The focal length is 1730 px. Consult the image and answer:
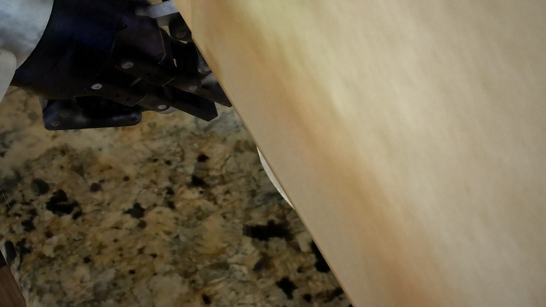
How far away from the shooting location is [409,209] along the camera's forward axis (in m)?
0.488

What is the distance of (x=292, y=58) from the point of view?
0.532 meters

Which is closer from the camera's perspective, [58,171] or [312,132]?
[312,132]

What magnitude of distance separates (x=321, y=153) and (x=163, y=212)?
596mm

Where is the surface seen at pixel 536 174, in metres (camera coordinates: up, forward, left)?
(-0.005, 0.396, -0.060)

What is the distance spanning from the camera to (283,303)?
1103mm

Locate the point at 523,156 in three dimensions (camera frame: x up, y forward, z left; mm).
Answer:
(-1, 398, -58)

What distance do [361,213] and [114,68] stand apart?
1.538 feet

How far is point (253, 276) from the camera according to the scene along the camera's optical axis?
1112 mm

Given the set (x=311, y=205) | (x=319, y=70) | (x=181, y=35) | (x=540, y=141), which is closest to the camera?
(x=540, y=141)

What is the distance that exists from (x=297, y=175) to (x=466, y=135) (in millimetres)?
160

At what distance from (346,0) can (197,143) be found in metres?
0.699

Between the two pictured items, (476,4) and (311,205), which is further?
(311,205)

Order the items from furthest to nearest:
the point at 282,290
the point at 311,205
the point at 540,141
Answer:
the point at 282,290, the point at 311,205, the point at 540,141

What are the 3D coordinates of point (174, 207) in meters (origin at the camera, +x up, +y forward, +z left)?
(-0.036, 1.135, 0.065)

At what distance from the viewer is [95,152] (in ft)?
3.787

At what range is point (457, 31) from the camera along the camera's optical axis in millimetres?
404

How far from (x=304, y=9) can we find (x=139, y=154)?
66.1 cm

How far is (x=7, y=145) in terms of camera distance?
115.5cm

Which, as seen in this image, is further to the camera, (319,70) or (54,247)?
(54,247)

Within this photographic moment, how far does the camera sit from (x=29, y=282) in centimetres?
110.9

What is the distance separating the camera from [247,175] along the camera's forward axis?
1149 millimetres

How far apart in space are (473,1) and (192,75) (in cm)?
62.7
